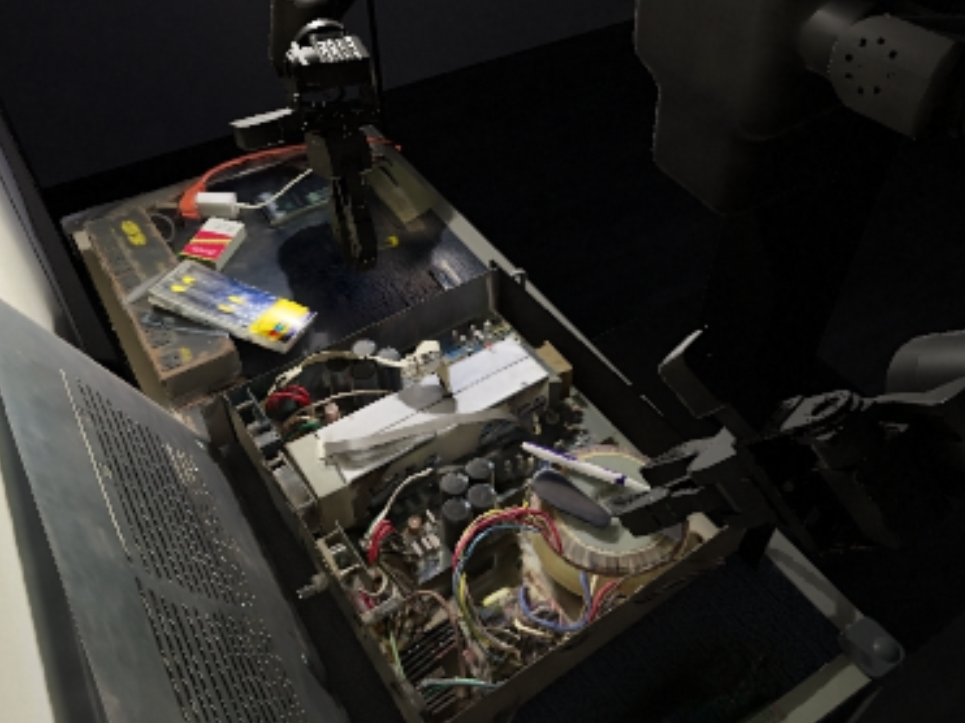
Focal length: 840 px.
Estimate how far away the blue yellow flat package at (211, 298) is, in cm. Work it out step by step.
Physical span ~ 20.2 cm
Edge pixels: (163, 278), (302, 335)
Apparent span = sqrt((302 - 163)**2 + (335 - 278)**2) = 150 px
Depth = focal length * physical span / apparent span = 840 * 20.2 / 150 = 113.1 cm
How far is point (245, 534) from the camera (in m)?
0.864
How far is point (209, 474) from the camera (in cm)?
89.2
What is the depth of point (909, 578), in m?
1.701
